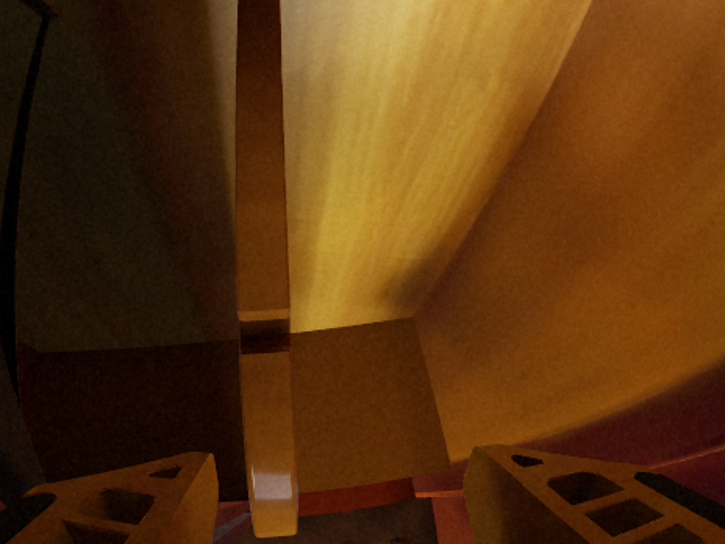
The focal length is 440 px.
Please estimate the fingertips' distance from the spot at (241, 127). A rough figure will do. Answer: 4in
Would the spot at (288, 335) remain out ahead of the end effector after it moves 4in forward? True or false? Answer: false
Which direction, left or right, aligns the end effector with the spot at (288, 335)? Answer: left
